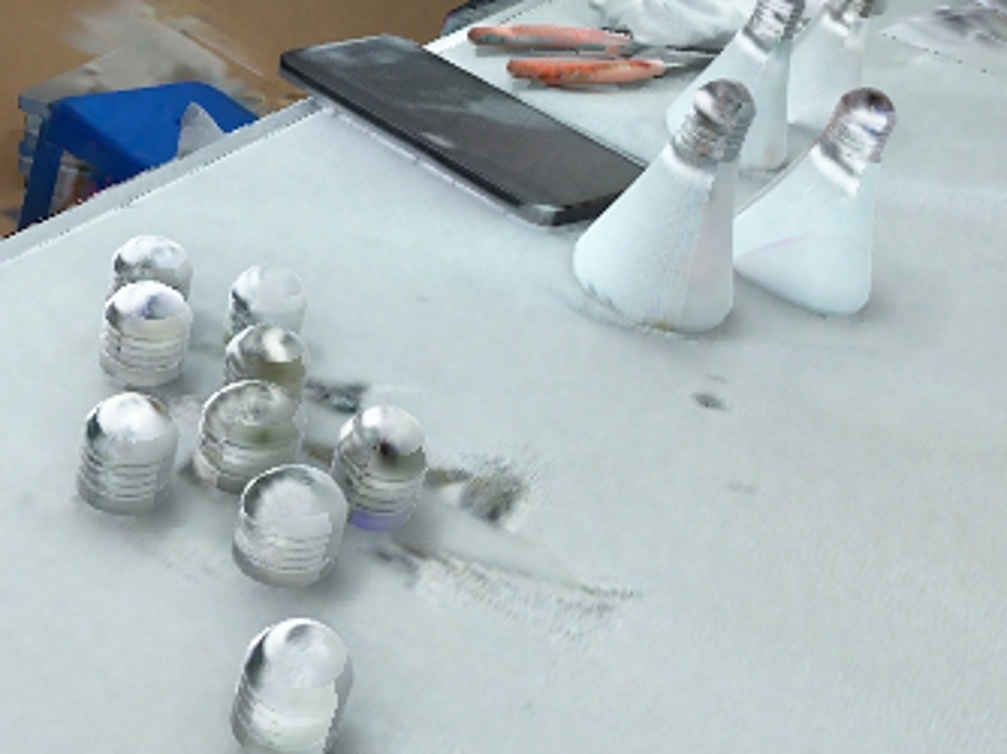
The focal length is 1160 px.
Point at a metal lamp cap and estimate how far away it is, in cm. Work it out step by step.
Pixel: (318, 665)
Opposite edges: (239, 675), (345, 704)
Size in the image = sqrt((345 - 239)**2 + (704 - 675)**2) = 110 px
Physical size ~ 2.5 cm
Depth = focal length * physical size / size in the image = 1160 * 2.5 / 110 = 26.4 cm
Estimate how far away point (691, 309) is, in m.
0.478
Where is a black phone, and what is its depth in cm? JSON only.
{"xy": [547, 170], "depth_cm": 55.5}
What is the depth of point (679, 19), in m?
0.797
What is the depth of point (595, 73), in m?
0.689
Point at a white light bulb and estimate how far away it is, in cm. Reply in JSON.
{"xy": [688, 288], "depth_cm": 47.5}
